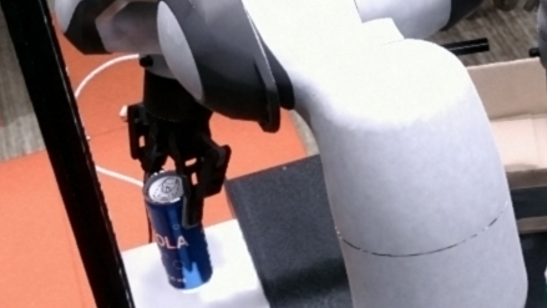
Operator: What's the range from the camera to the blue can at <196, 264>? Measure in cm. Digits only.
Robot: 151
Operator: From the camera, how far is the spot at <64, 109>? Measure in cm. Digits only.
Robot: 120
Operator: Estimate depth: the spot at <393, 193>. Measure in cm. Digits only.
Robot: 84
Operator: the spot at <492, 147> or the spot at <147, 41> nearer to camera
Robot: spot at <492, 147>
Operator: Let me know the depth of the spot at <136, 107>. Measure in cm. Digits only.
Robot: 148
Operator: What's the distance between the blue can at <196, 264> and the spot at <147, 41>? Measure in cm. Digits only.
Robot: 33
Operator: Between the spot at <216, 267> and the spot at <71, 259>, which is at greater depth?
Robot: spot at <71, 259>
Operator: Report the point-to-point distance between the spot at <393, 193> and the spot at <492, 147>. Measure in cm. Digits only.
Robot: 7
